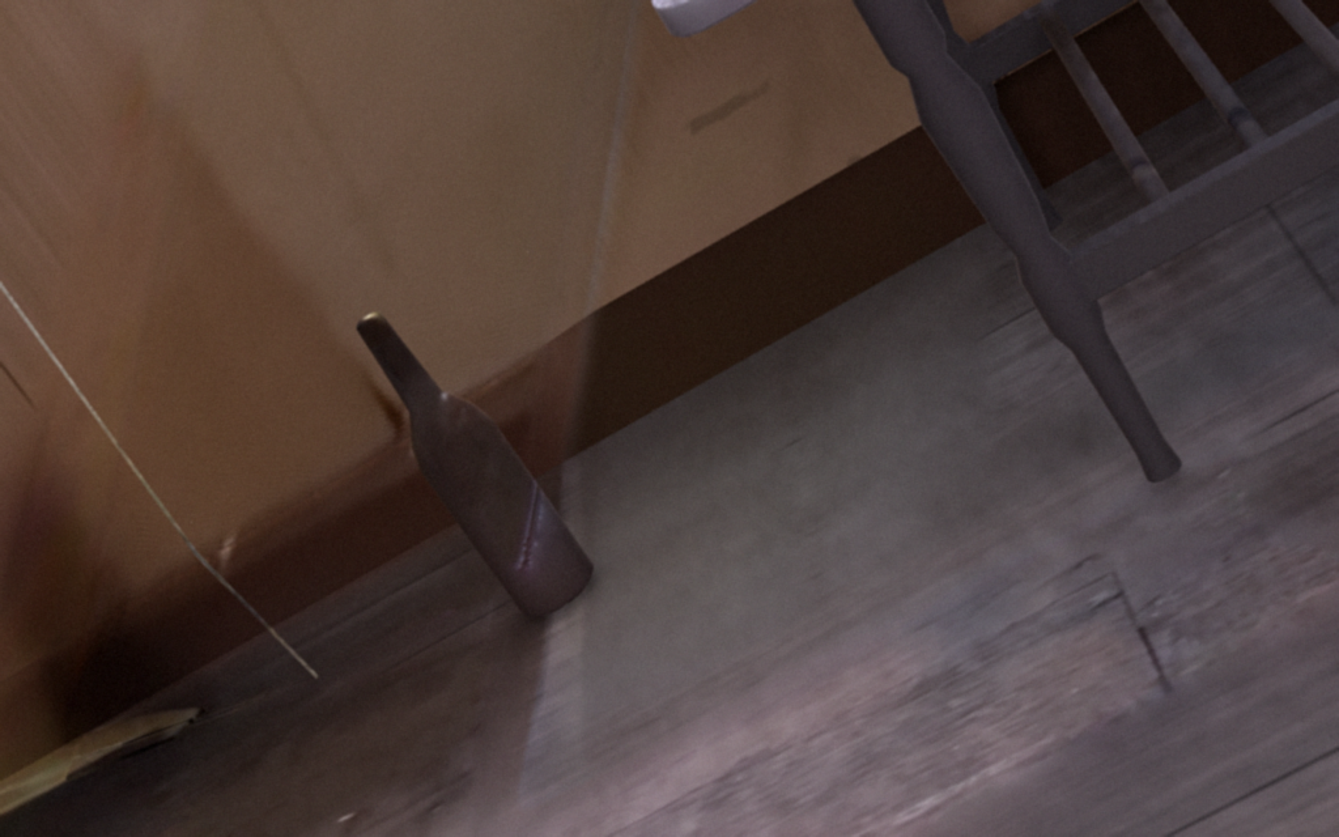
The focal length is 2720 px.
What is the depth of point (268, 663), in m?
2.197
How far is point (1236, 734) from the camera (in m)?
1.399
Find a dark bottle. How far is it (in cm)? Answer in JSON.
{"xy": [480, 458], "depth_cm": 192.5}
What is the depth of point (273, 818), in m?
1.952
